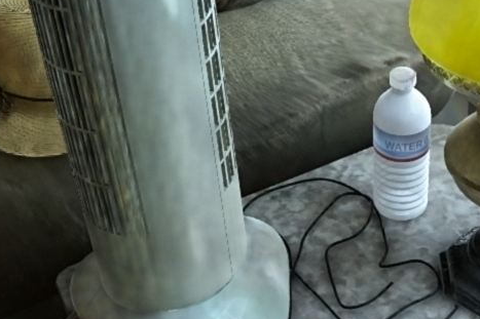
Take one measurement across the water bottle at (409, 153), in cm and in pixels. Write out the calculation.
Real size ≈ 6.4 cm
Edge pixels: (373, 153), (429, 153)
Apparent size = 429 - 373 = 56 px
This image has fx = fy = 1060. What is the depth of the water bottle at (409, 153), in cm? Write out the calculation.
Depth = focal length · real size / apparent size = 1060 · 6.4 / 56 = 121.1 cm
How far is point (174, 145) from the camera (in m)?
0.946
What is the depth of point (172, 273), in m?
1.034
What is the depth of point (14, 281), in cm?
121.6
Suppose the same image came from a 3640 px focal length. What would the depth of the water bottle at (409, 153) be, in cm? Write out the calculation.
Depth = focal length · real size / apparent size = 3640 · 6.4 / 56 = 416.0 cm
